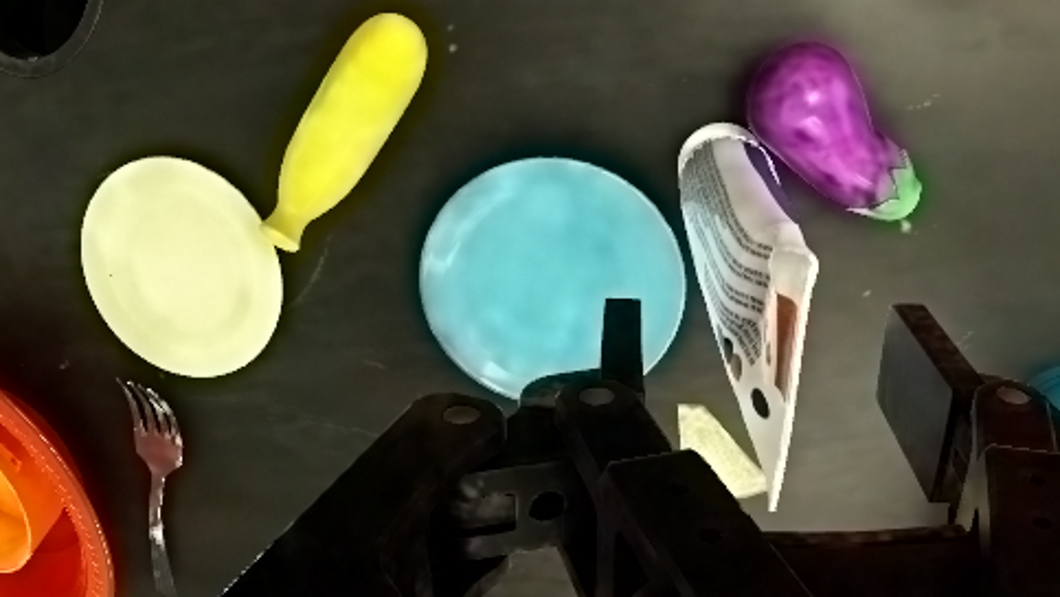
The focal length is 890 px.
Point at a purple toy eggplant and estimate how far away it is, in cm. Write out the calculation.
Pixel: (806, 132)
Edge pixels: (790, 167), (868, 115)
Size in pixels = √((868 − 790)² + (167 − 115)²) = 94 px
Physical size ≈ 3.2 cm
Depth = focal length × physical size ÷ size in pixels = 890 × 3.2 ÷ 94 = 30.3 cm
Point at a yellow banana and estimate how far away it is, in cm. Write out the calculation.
Pixel: (317, 163)
Edge pixels: (306, 109), (377, 154)
Size in pixels = √((377 − 306)² + (154 − 109)²) = 84 px
Physical size ≈ 3.0 cm
Depth = focal length × physical size ÷ size in pixels = 890 × 3.0 ÷ 84 = 31.8 cm
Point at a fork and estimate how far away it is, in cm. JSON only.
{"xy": [163, 448], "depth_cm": 36.8}
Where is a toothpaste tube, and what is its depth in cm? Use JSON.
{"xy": [749, 266], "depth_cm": 19.1}
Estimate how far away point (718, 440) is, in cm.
35.9
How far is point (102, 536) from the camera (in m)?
0.331
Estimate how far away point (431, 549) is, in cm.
12.1
